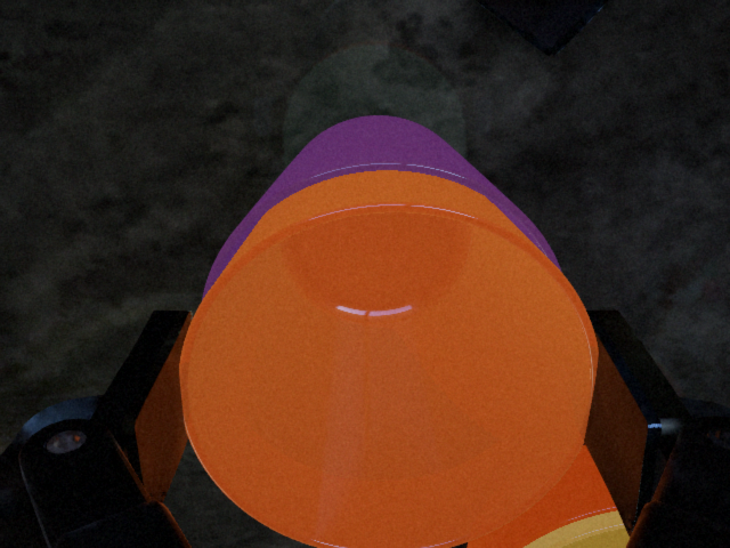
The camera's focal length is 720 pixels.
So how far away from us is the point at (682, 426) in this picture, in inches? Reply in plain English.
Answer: It's roughly 3.9 inches from the lens.
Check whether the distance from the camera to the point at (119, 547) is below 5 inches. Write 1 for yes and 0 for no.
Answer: 1
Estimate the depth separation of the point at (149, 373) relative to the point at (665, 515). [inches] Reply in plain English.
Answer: Looks like 1.5 inches.
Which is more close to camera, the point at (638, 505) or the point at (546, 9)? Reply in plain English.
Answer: I'd say the point at (638, 505).
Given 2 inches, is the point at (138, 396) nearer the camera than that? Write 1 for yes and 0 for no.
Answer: 0
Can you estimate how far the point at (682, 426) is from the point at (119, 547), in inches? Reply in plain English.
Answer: Around 2.9 inches.
